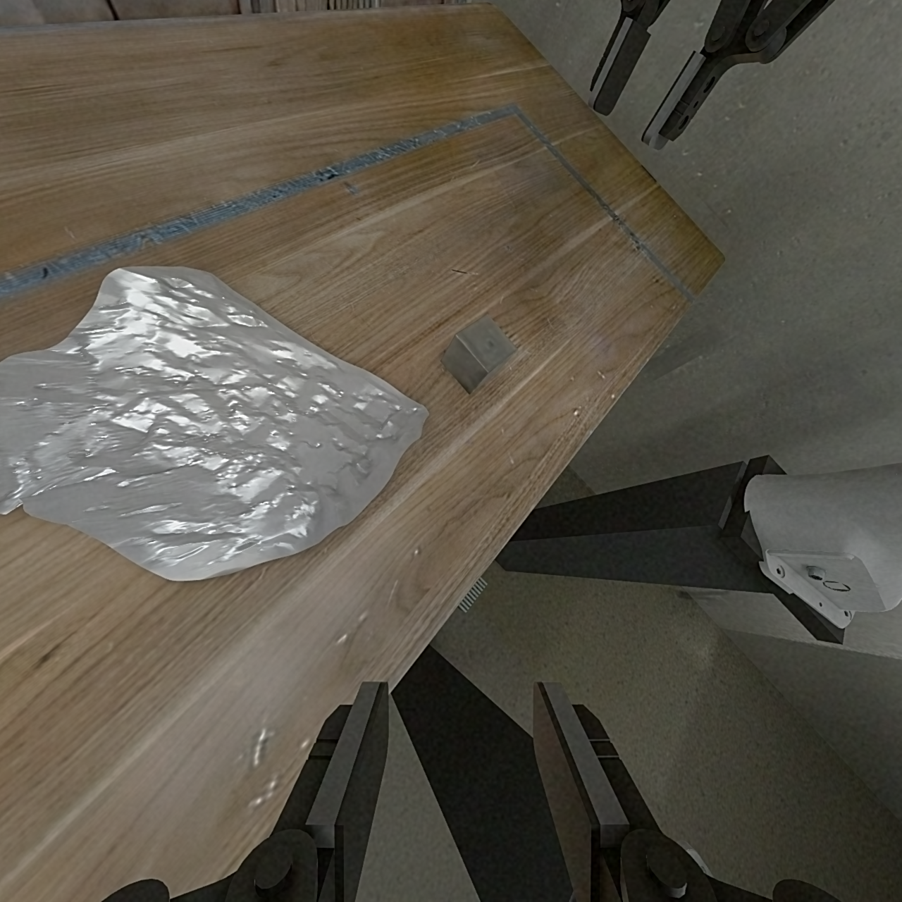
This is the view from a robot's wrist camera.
which way to nudge the arm for point (x=518, y=403), left or right
In the photo, point (x=518, y=403) is found to the right of the gripper.
which way to nudge the arm for the aluminum foil at (x=249, y=412), left or right
In the photo, the aluminum foil at (x=249, y=412) is found to the left of the gripper.
which way to nudge the arm for the grey block at (x=477, y=354), left or right
In the photo, the grey block at (x=477, y=354) is found to the right of the gripper.
which way to nudge the arm for point (x=124, y=428), left or right
In the photo, point (x=124, y=428) is found to the left of the gripper.
which way to nudge the arm for point (x=38, y=421), left or right
In the photo, point (x=38, y=421) is found to the left of the gripper.
How far past the fingertips, in the pointing direction, is the grey block at (x=477, y=354)?
The axial distance from the jaws to the grey block at (x=477, y=354) is 257 millimeters.
how far forward must the claw go to be level with point (x=124, y=428)
The gripper's remaining advance to be level with point (x=124, y=428) is 170 millimeters.
